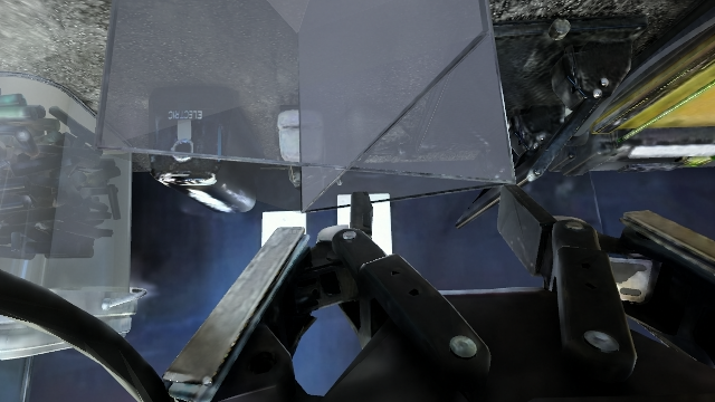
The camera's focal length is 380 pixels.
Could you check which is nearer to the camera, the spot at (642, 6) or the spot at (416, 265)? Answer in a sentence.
The spot at (642, 6) is closest.
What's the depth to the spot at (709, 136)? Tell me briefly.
0.417 m from the camera.
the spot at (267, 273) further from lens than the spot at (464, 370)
yes
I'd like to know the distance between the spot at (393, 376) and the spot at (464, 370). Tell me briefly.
Around 0.015 m, point to point.
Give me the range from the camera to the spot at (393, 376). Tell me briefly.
Depth: 0.076 m.
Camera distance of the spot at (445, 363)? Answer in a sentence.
I'd say 0.070 m.
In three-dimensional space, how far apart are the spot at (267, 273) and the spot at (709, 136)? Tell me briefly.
About 0.524 m apart.
